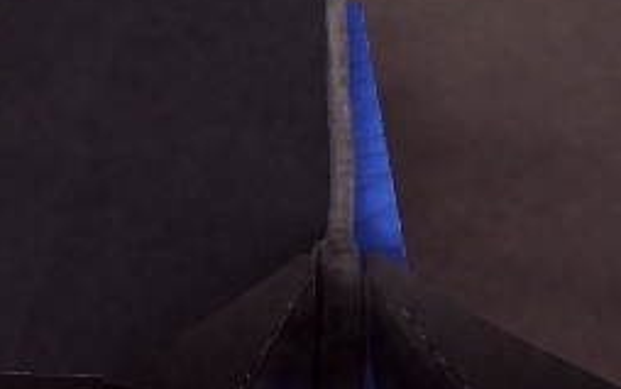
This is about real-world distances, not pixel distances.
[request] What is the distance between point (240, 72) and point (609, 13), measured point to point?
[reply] 255mm
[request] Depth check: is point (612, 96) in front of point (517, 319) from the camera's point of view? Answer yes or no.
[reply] No
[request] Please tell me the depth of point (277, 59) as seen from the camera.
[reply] 136mm
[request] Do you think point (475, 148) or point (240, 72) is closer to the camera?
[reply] Point (240, 72)
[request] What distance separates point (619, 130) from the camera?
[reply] 248mm
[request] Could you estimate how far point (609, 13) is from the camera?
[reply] 285mm
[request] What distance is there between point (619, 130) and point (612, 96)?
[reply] 22mm
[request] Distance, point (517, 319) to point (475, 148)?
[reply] 84mm
